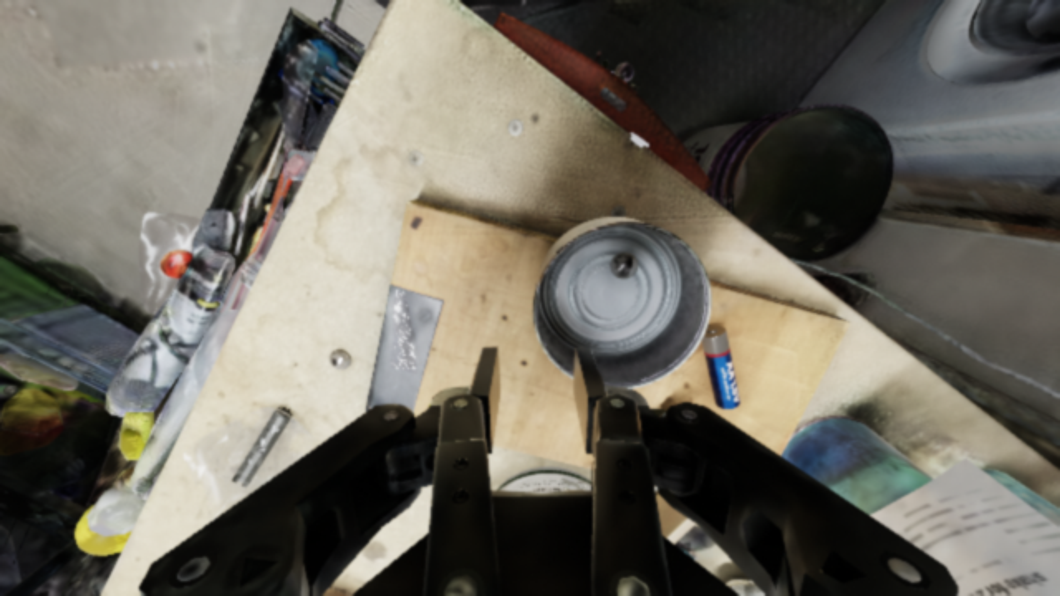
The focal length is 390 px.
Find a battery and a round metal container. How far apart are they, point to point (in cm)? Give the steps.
Battery: pixel (716, 343), depth ≈ 21.8 cm
Round metal container: pixel (585, 298), depth ≈ 22.1 cm
Difference across the image ≈ 7.6 cm
Depth difference = 22.1 - 21.8 = 0.3 cm
Straight-line distance = sqrt(difference across the image^2 + depth difference^2) = sqrt(7.6^2 + 0.3^2) = 7.6 cm
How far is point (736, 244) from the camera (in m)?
0.234
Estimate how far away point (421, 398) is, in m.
0.248
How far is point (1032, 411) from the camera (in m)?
0.369
